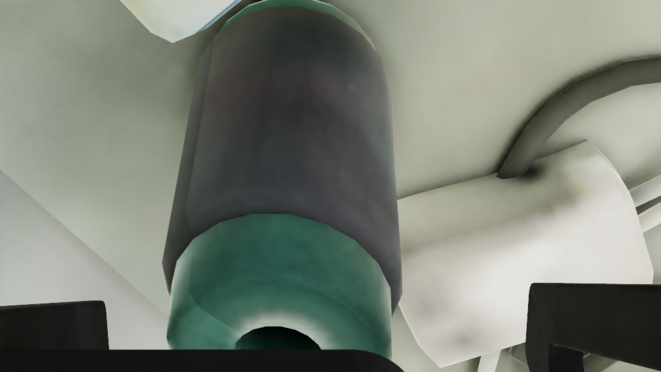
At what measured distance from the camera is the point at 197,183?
148 millimetres

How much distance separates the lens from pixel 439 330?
0.24 meters

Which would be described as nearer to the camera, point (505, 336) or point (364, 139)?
point (364, 139)

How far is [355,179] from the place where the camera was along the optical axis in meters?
0.15

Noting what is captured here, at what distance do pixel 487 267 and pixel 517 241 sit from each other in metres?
0.01

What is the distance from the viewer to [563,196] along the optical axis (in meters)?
0.22

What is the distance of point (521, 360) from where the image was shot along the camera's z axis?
0.28m

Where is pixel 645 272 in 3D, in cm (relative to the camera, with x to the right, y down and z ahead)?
(9.1, 2.5, 23.1)

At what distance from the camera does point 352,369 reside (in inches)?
2.45

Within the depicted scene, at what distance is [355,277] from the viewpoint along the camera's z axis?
0.433 ft

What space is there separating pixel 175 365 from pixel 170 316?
0.07m

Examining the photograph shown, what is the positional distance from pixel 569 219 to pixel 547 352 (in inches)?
3.75

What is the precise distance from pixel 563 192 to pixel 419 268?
0.151 feet

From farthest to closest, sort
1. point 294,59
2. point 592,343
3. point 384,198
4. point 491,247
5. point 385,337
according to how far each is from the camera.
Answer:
point 491,247 > point 294,59 > point 384,198 > point 385,337 > point 592,343

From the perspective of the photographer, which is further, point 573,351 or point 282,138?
point 282,138

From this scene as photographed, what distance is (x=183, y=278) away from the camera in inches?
5.27

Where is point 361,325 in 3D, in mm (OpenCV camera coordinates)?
(5, 23, 130)

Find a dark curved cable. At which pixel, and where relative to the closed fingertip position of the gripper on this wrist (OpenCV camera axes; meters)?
(539, 124), offset (0.063, -0.044, 0.086)
